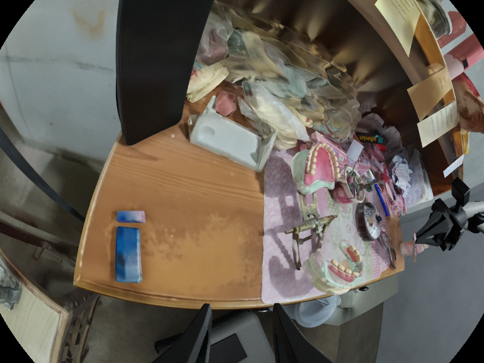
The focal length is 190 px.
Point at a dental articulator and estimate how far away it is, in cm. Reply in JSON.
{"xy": [350, 275], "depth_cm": 16.3}
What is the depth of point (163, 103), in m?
0.17
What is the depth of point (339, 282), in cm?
16.2
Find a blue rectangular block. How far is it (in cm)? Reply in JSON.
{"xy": [125, 253], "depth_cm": 13.7}
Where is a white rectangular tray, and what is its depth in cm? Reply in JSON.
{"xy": [210, 125], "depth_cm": 22.9}
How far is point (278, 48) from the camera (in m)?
0.26
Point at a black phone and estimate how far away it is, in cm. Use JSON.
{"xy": [156, 92], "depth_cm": 15.2}
